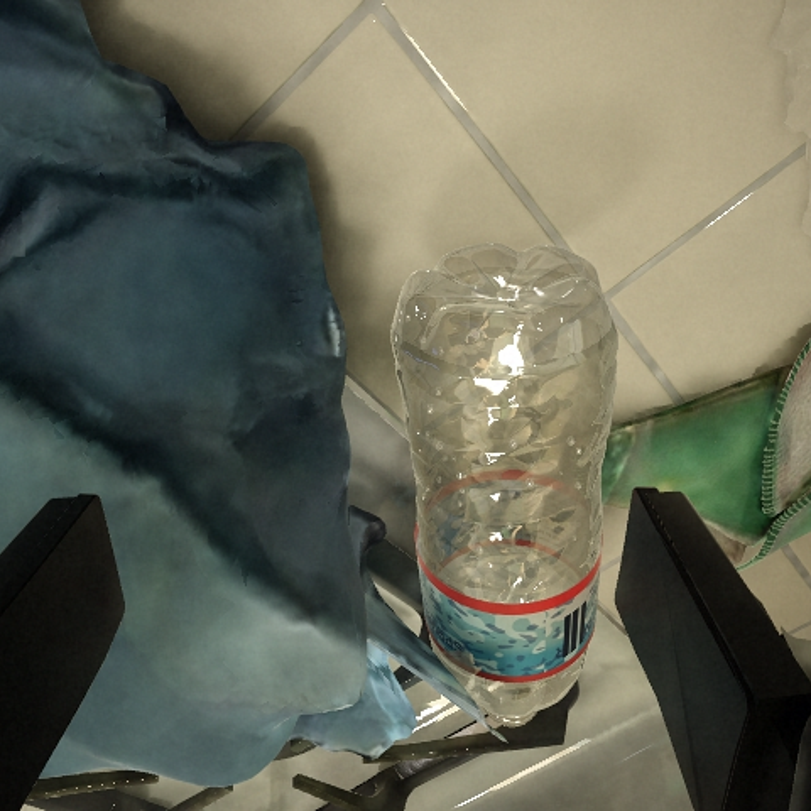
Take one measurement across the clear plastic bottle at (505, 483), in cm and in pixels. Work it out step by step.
Actual span: about 5.5 cm
Opposite edges: (417, 494), (601, 472)
Apparent span = sqrt((601 - 417)^2 + (494 - 472)^2) = 185 px
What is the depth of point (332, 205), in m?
0.20
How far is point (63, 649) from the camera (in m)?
0.09
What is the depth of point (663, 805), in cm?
36.2
